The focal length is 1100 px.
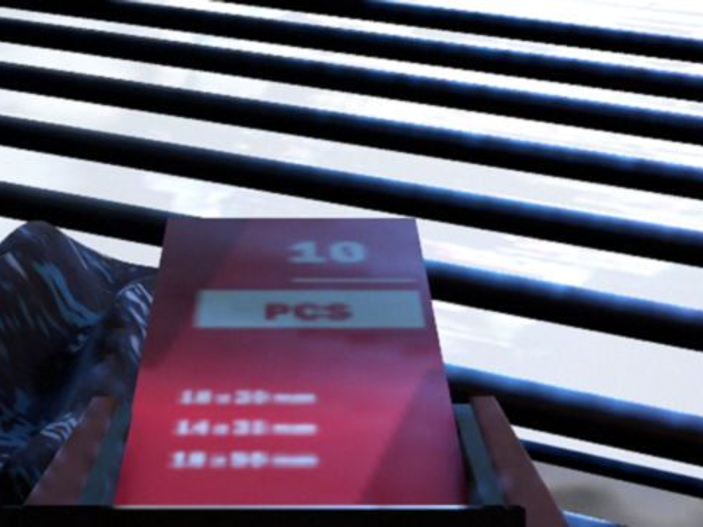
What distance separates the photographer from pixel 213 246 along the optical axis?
22.2 centimetres

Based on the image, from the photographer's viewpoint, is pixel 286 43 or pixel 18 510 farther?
pixel 286 43

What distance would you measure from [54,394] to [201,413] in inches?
4.41

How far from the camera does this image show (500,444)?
165 millimetres

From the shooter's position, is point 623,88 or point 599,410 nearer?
point 599,410

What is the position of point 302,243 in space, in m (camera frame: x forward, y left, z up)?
(0.224, 0.010, 0.004)

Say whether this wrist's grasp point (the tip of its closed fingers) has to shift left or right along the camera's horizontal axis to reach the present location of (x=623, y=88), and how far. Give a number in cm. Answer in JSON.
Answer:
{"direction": "right", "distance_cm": 13.5}

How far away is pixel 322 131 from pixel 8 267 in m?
0.201

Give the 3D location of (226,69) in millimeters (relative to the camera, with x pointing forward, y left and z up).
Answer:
(510, 58, 90)

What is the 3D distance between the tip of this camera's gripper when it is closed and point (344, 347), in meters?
0.020

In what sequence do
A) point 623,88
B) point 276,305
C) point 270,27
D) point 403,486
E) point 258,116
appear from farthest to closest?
1. point 270,27
2. point 623,88
3. point 258,116
4. point 276,305
5. point 403,486

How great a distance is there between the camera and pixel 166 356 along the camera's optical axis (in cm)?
18.9

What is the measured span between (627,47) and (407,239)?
0.365m

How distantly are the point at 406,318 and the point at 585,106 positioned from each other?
29.5 cm

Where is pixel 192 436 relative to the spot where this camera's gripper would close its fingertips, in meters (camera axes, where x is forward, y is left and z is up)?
(-0.015, 0.015, 0.004)

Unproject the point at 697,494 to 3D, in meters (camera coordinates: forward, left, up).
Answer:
(0.645, -0.201, -0.134)

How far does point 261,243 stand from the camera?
0.223 meters

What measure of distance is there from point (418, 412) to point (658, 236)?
22.1 centimetres

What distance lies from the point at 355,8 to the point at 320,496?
455mm

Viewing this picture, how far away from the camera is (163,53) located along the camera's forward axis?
20.29 inches

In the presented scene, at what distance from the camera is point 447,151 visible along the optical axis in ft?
1.443

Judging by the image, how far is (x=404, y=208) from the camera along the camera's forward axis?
15.65 inches

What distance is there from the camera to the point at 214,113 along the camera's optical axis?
0.462 meters

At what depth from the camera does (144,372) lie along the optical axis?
0.608 ft

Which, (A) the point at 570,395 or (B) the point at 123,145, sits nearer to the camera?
(A) the point at 570,395

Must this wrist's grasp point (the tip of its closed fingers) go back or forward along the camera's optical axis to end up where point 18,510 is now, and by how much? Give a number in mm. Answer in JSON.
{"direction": "back", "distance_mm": 131}

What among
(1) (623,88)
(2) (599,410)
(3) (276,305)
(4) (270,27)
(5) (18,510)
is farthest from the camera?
(4) (270,27)
